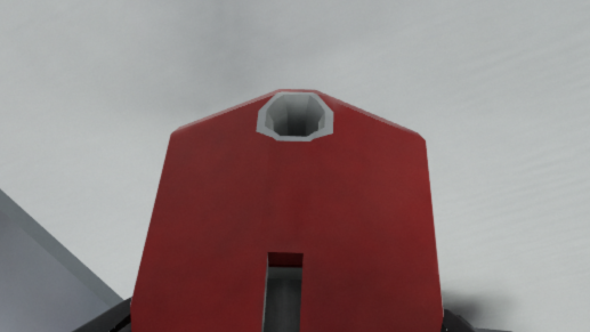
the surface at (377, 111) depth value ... 9 inches
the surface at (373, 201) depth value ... 5 inches
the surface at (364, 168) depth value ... 5 inches
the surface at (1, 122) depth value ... 9 inches
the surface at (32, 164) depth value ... 10 inches
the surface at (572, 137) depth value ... 9 inches
